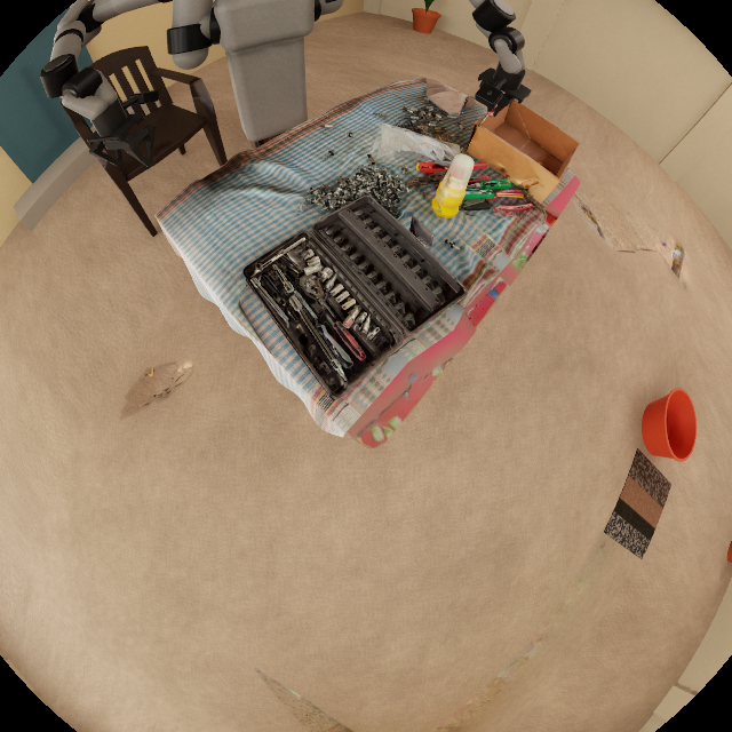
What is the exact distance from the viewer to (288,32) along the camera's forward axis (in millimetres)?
380

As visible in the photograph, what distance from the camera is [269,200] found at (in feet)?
1.77

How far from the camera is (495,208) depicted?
564mm

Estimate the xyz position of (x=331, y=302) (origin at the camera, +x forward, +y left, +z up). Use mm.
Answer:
(466, 51, 94)

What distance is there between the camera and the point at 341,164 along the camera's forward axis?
57.2 cm

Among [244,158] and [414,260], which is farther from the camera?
[244,158]

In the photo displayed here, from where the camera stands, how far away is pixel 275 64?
1.521 ft

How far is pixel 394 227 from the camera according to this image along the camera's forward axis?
514mm

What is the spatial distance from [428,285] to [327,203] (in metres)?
0.25

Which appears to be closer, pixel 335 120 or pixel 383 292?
pixel 383 292

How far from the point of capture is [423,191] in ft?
1.87

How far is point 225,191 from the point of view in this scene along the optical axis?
0.54m

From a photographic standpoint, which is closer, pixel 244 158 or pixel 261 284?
pixel 261 284

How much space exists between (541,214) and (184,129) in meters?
1.43

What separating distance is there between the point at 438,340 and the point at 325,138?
524 millimetres

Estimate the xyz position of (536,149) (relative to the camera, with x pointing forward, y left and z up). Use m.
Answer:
(0.660, -0.474, 0.600)

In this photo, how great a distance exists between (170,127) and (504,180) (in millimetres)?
1435
